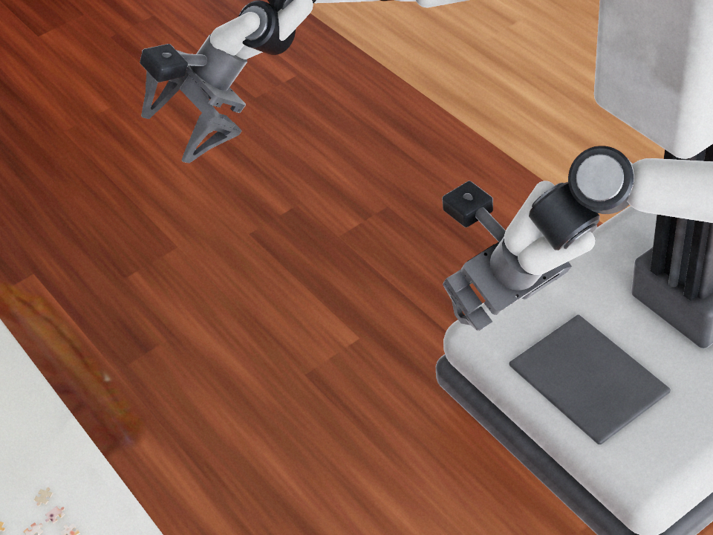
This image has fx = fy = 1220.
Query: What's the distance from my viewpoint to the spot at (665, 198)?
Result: around 1.17 m
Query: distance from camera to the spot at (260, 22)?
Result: around 1.47 m
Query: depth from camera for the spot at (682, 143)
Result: around 1.47 m
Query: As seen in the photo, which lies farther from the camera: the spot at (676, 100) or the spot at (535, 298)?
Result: the spot at (535, 298)
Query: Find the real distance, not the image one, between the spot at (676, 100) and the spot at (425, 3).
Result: around 0.37 m
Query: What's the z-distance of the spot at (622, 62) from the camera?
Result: around 1.48 m
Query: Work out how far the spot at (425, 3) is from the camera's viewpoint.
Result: around 1.60 m
